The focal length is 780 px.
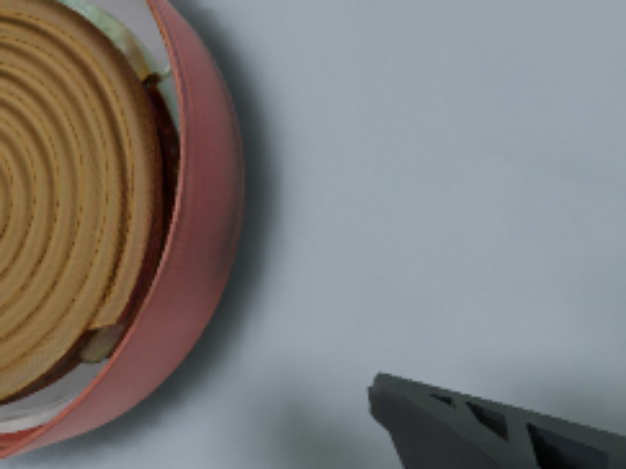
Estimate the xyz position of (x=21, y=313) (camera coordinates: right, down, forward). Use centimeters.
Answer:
(-7.5, 2.1, 19.3)

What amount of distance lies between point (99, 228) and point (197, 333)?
0.043 m

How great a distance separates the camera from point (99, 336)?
0.193 metres

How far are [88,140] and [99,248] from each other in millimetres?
28

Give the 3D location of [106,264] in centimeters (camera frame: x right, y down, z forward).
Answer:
(-5.2, 0.8, 18.9)

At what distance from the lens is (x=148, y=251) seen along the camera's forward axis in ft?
0.620

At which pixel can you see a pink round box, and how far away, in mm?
[199,246], 188 mm

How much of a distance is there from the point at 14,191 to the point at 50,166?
0.013 metres

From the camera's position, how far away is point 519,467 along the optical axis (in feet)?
0.291

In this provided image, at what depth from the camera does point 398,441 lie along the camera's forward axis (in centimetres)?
11.5

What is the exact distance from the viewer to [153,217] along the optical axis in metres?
0.188

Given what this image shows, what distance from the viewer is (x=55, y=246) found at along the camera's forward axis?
0.193 metres

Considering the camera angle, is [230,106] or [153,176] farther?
[230,106]

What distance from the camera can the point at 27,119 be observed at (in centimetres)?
19.8

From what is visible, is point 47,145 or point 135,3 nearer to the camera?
point 47,145

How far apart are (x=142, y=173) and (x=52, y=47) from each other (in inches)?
1.78

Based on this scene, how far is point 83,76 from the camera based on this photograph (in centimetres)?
19.6
